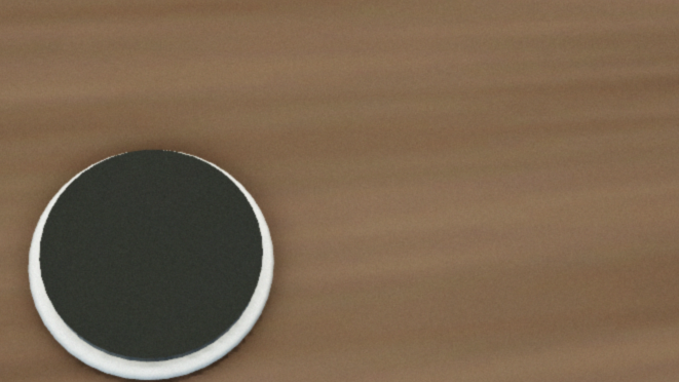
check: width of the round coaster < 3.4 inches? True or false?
True.
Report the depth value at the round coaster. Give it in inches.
5.4 inches.
